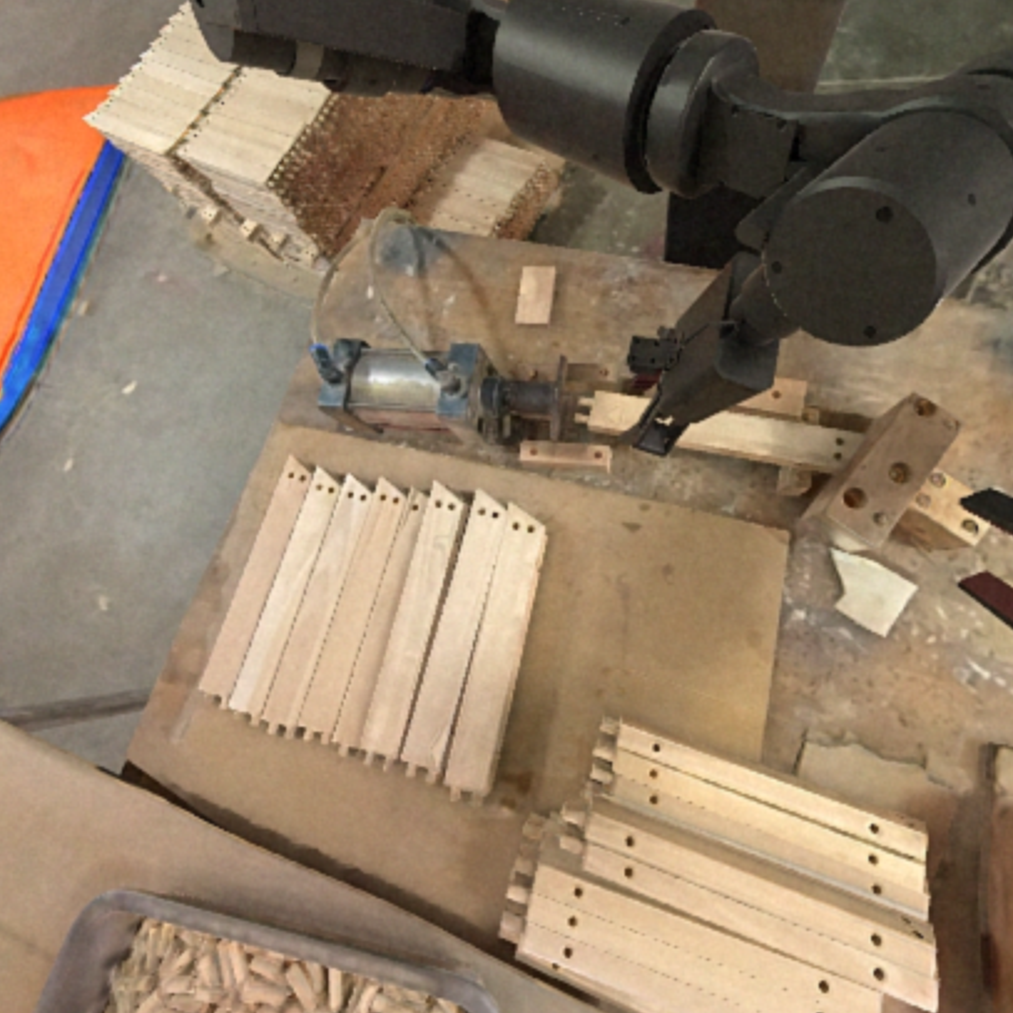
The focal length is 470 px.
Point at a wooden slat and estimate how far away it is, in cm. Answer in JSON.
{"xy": [377, 533], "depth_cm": 57.2}
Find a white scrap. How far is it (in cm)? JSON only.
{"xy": [864, 601], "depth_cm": 49.5}
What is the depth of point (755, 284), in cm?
28.1
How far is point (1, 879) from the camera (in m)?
0.48
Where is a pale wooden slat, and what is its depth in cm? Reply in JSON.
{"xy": [805, 439], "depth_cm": 50.0}
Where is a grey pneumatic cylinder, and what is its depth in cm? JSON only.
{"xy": [464, 394], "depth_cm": 52.1}
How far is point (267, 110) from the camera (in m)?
1.10
